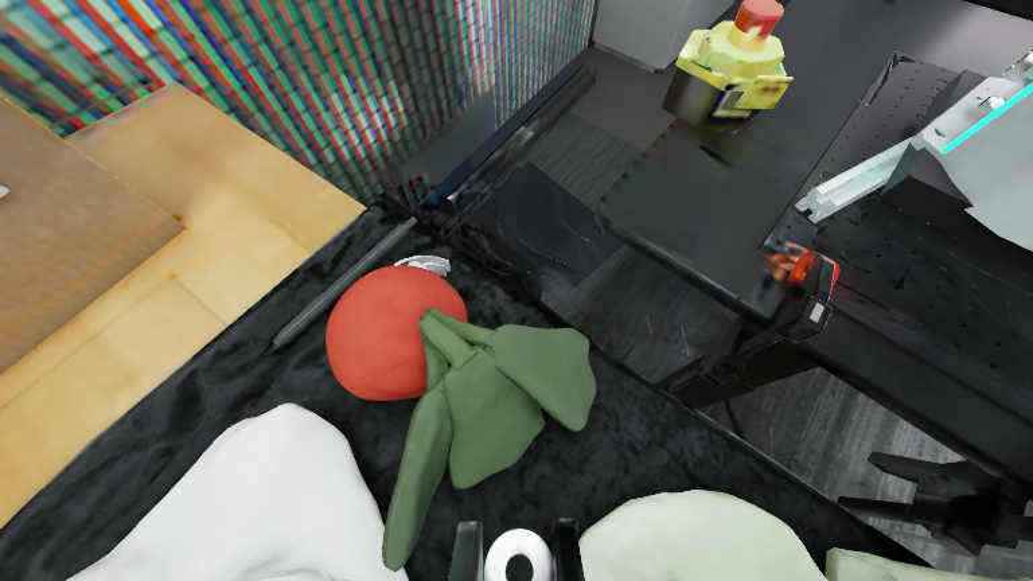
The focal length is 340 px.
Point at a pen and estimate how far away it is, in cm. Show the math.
Position in the image: (315, 312)
Opposite edges: (263, 355), (416, 219)
Span in pixels = √((416 − 263)² + (355 − 219)²) = 205 px
Actual span ≈ 14.2 cm
Depth = focal length × actual span ÷ span in pixels = 340 × 14.2 ÷ 205 = 23.6 cm
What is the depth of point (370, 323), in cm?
17.7
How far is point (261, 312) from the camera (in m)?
0.25
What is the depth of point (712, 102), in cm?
38.0
